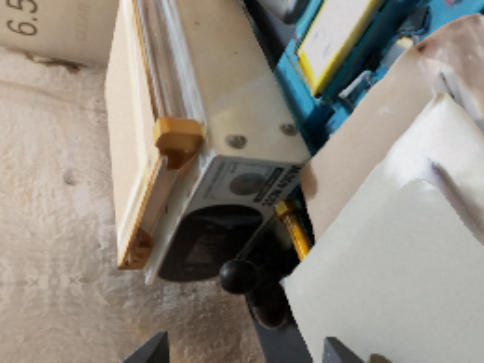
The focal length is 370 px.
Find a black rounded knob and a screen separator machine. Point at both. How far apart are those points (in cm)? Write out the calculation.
Black rounded knob: pixel (265, 278), depth ≈ 24.2 cm
Screen separator machine: pixel (185, 149), depth ≈ 17.6 cm
Difference in the image plane ≈ 8.7 cm
Depth difference = 24.2 - 17.6 = 6.6 cm
Distance = sqrt(difference in the image plane^2 + depth difference^2) = sqrt(8.7^2 + 6.6^2) = 10.9 cm
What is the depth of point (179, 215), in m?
0.202
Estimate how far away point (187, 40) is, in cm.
21.1
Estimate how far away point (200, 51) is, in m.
0.209
